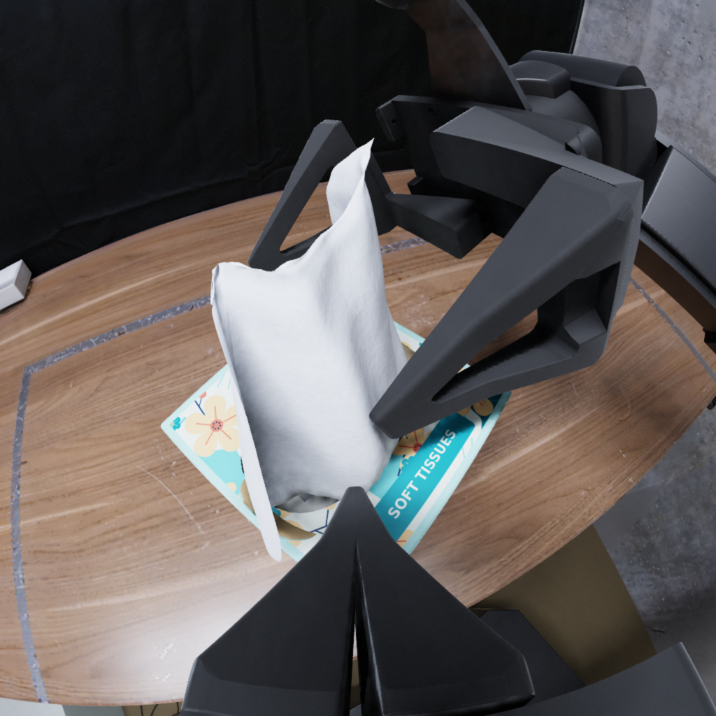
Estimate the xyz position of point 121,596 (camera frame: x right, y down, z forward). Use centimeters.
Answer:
(-23.2, 23.3, 25.1)

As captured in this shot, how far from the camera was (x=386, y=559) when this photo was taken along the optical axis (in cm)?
6.1

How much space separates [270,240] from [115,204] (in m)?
0.604

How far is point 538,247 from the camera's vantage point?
0.069 m

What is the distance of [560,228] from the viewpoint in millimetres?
66

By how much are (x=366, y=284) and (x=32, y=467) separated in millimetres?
495

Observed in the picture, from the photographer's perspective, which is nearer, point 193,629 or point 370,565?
point 370,565

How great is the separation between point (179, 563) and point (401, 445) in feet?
0.934

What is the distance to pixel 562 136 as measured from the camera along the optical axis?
0.258 feet

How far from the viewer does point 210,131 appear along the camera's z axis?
0.511m

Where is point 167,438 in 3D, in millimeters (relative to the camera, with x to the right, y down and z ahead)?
(-210, 88, 358)

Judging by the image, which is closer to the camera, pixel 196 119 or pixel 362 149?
pixel 362 149

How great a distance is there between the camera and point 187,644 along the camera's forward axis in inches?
9.21

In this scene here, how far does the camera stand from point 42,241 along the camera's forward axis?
1.643 ft

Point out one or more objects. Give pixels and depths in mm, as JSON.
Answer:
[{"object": "tissue", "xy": [277, 335], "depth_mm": 78}]

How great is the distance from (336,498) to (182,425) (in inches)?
2.83

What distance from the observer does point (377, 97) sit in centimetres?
57.7

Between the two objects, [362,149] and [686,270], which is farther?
[686,270]
